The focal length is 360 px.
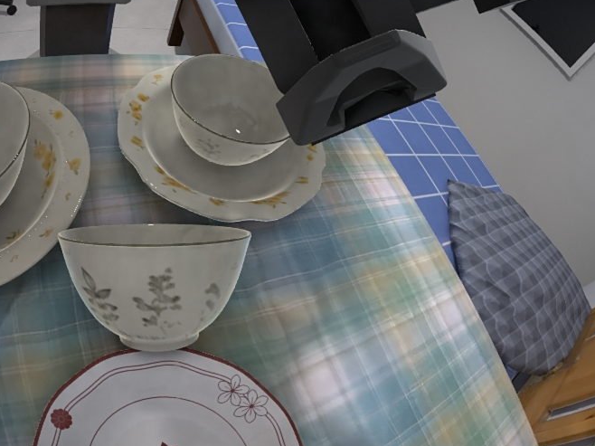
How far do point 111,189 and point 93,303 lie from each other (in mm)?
150

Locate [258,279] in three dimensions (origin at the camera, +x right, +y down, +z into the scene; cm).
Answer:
(-3.5, 5.1, 31.5)

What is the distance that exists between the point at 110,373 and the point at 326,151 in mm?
357

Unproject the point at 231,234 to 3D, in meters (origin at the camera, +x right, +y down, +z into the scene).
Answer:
(-0.050, 0.009, 0.266)

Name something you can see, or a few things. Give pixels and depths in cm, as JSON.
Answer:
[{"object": "flowered bowl", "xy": [150, 289], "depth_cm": 17.1}, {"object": "grey plaid bedding", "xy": [533, 286], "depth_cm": 85.3}]

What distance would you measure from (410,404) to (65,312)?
31.6 centimetres

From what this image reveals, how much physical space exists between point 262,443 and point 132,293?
0.14 m

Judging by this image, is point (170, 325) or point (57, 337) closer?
point (170, 325)

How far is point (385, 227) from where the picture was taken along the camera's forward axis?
426mm

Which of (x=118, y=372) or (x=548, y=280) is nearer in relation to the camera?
(x=118, y=372)

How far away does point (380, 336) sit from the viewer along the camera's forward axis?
338mm

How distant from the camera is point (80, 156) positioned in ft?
0.86

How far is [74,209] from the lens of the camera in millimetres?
236

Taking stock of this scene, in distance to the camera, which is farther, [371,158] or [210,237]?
[371,158]

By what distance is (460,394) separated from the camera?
33.8cm

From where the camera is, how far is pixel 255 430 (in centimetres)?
22.4

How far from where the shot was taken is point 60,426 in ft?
0.53

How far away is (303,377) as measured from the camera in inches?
11.10
